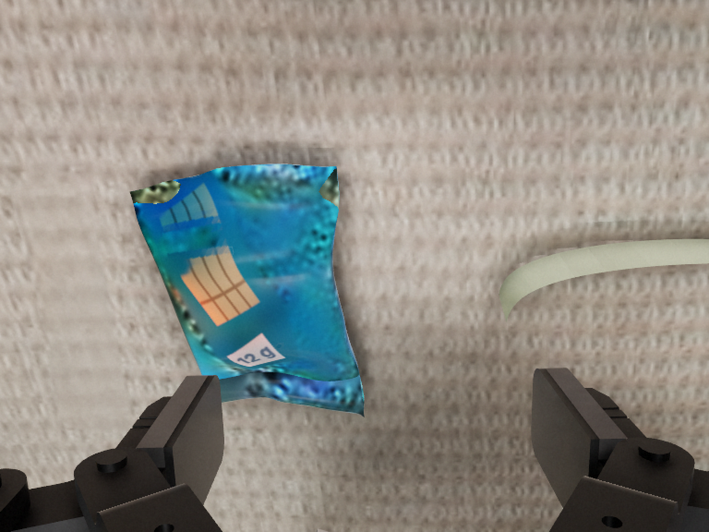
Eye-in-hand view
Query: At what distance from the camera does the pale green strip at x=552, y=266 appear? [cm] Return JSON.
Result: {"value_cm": 20.4}
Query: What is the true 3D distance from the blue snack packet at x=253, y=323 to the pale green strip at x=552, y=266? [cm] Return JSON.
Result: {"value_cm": 9.8}
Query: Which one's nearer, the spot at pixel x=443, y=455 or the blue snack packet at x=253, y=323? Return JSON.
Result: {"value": "blue snack packet at x=253, y=323"}
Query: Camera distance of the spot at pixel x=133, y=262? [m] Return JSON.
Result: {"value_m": 0.218}
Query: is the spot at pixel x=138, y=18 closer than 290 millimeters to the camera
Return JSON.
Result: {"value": true}
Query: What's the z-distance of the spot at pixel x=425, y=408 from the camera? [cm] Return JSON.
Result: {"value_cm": 23.8}
